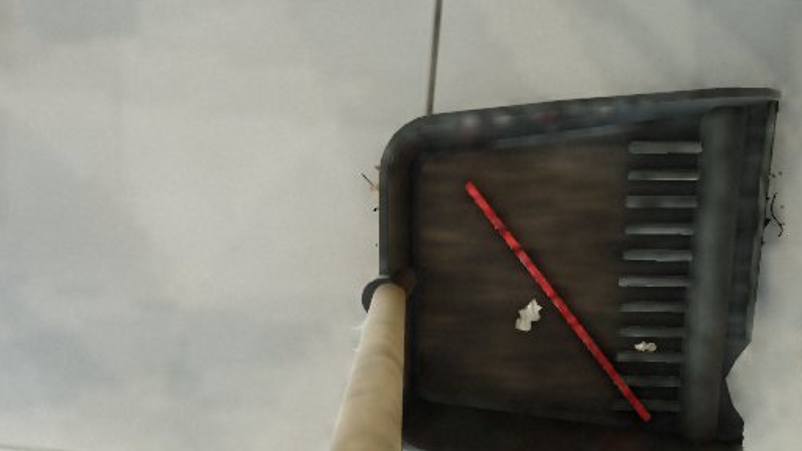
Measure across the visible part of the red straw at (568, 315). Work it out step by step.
Physical size ≈ 21.3 cm
Edge pixels: (468, 184), (647, 419)
Apparent size = √((647 - 468)² + (419 - 184)²) = 295 px
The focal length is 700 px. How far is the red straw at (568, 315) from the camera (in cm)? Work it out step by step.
Distance from the camera = focal length · physical size / apparent size = 700 · 21.3 / 295 = 50.5 cm
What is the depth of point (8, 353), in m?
0.599
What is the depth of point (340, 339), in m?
0.565
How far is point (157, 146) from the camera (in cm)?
54.7
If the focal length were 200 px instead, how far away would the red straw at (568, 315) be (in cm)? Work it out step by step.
Distance from the camera = focal length · physical size / apparent size = 200 · 21.3 / 295 = 14.4 cm
